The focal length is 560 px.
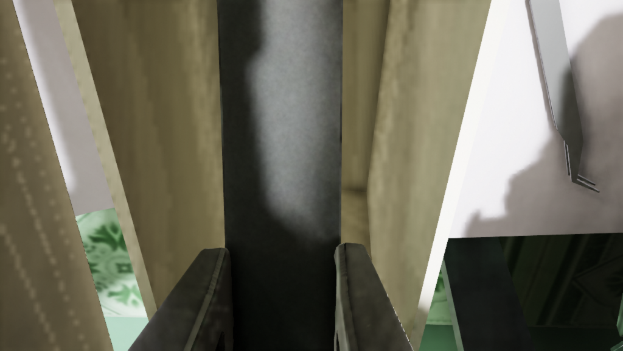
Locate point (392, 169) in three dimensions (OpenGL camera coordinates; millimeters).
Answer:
(22, 2, -151)

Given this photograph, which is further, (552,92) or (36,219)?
(552,92)

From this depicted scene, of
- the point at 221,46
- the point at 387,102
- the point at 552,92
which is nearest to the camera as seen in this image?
the point at 221,46

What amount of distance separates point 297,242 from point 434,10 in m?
0.050

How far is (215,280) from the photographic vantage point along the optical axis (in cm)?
9.0

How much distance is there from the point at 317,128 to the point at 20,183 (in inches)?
1.88

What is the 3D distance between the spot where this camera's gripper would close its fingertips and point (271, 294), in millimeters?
6

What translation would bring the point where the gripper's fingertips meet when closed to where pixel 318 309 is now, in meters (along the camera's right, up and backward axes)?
(0.007, -0.008, -0.001)

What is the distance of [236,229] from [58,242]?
0.030 meters

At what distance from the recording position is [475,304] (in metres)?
0.378

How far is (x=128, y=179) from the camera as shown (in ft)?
0.311

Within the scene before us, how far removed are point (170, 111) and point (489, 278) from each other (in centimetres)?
32.3

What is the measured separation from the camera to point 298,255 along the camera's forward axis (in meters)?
0.104

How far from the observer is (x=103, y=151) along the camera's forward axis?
0.288 feet

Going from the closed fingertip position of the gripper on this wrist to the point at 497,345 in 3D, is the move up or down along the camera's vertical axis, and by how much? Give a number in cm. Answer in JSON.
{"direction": "down", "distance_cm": 8.9}

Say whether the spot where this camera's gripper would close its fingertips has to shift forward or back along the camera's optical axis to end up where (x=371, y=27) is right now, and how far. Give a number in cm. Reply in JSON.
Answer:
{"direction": "forward", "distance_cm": 7.1}

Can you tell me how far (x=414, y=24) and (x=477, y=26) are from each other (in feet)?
0.171

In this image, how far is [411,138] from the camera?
12.4 cm

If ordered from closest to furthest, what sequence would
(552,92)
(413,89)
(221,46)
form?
(221,46), (413,89), (552,92)

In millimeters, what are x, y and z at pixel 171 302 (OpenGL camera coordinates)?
(-21, -19, -84)

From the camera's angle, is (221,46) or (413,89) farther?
(413,89)

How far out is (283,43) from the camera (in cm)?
9.7

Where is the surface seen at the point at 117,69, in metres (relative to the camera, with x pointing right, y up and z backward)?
(-0.031, 0.017, -0.089)

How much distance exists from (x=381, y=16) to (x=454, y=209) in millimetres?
97

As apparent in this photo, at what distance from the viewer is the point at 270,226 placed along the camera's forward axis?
103 millimetres

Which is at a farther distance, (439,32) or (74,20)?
(439,32)

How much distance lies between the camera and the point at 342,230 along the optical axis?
0.202m
